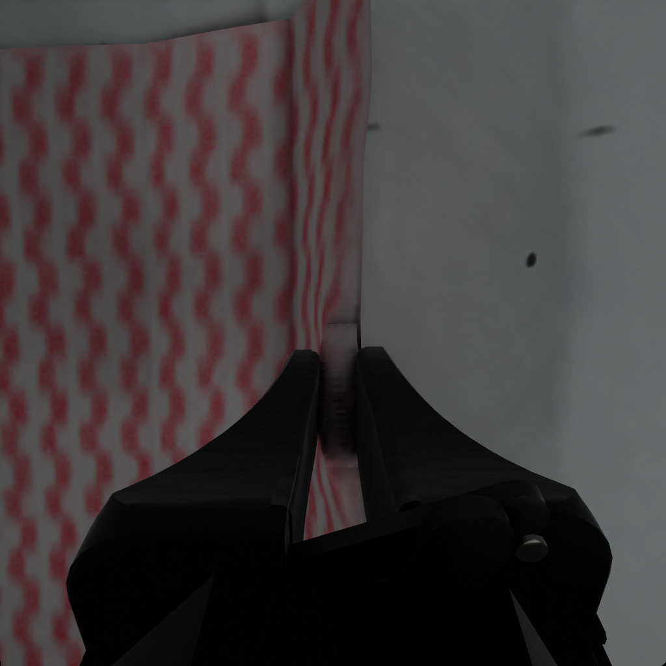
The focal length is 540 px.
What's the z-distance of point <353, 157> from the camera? The camera is 13.4 centimetres from point <353, 157>.
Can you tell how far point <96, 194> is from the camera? 19.2 centimetres.
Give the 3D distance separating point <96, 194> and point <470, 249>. Estimated: 13.5 centimetres.
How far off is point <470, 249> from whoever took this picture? Point <470, 249> sits about 19.4 centimetres away.
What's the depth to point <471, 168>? Depth: 19.2 centimetres.
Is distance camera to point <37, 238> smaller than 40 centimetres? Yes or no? yes
